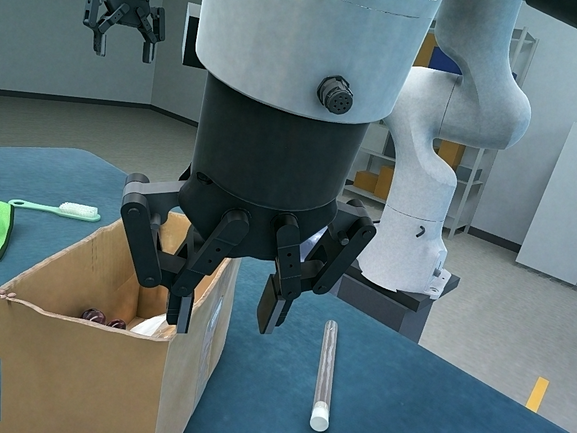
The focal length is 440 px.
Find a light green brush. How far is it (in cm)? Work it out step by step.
Pixel: (74, 210)
Opposite edges: (12, 199), (100, 215)
Span in the image = √((100 - 12)² + (215 - 199)²) = 89 px
Actual span ≈ 16.3 cm
Depth = focal length · actual span / span in the image = 440 · 16.3 / 89 = 80.6 cm
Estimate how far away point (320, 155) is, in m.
0.176
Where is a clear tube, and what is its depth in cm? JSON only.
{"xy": [327, 344], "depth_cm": 58.4}
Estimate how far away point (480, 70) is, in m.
0.655
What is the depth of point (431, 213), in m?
0.767
